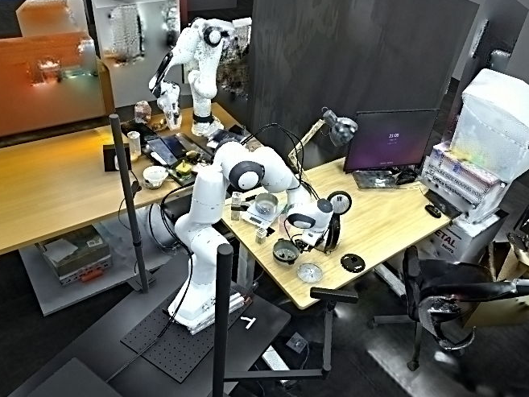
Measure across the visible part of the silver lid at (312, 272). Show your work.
True size ≈ 11.9 cm
Opposite edges: (297, 272), (322, 272)
Size in pixels = 322 − 297 = 25 px
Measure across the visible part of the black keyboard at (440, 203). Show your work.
True size ≈ 23.0 cm
Opposite edges: (426, 193), (457, 216)
Size in pixels = √((457 − 426)² + (216 − 193)²) = 39 px
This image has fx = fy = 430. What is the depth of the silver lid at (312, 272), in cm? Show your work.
Depth = focal length × true size ÷ size in pixels = 430 × 11.9 ÷ 25 = 204.7 cm
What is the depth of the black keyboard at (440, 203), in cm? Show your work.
Depth = focal length × true size ÷ size in pixels = 430 × 23.0 ÷ 39 = 253.6 cm
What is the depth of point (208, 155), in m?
2.65
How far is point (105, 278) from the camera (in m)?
2.66
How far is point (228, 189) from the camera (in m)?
3.55
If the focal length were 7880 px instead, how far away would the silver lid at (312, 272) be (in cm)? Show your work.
Depth = focal length × true size ÷ size in pixels = 7880 × 11.9 ÷ 25 = 3750.9 cm
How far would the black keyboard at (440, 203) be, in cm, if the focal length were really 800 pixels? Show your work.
Depth = focal length × true size ÷ size in pixels = 800 × 23.0 ÷ 39 = 471.8 cm
